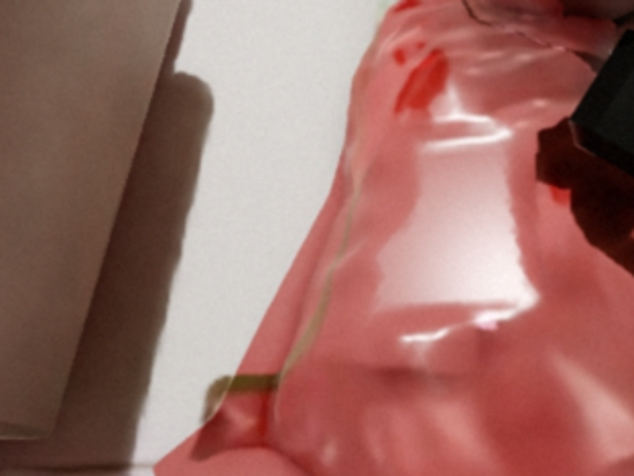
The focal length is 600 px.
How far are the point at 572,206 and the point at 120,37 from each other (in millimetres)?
263

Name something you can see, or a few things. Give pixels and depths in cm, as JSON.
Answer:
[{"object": "red plastic bag", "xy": [454, 287], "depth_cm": 22.6}]

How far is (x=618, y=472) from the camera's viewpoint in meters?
0.215

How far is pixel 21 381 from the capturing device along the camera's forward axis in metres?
0.283

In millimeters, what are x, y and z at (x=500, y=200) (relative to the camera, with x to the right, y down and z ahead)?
(77, -16, 234)

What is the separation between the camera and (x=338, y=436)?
0.767 feet

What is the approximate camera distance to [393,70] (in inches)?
11.20

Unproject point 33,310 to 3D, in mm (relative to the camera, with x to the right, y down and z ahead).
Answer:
(-119, 29, 288)

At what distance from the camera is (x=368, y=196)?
27.0cm

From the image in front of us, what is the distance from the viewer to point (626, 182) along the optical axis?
0.678 feet

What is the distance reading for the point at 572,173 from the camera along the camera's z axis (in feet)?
0.713

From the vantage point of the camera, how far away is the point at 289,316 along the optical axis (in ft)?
0.952
